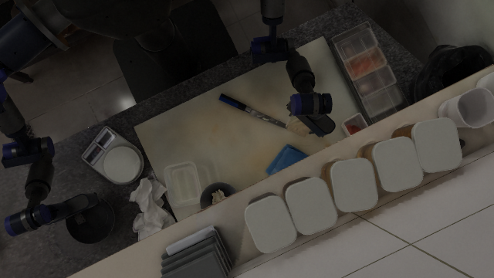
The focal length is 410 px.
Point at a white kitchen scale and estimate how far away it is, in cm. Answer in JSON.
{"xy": [111, 149], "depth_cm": 155.5}
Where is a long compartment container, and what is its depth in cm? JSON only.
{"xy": [370, 72], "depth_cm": 148.8}
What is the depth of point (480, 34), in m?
1.360
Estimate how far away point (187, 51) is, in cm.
180.4
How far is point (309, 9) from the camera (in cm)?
251.9
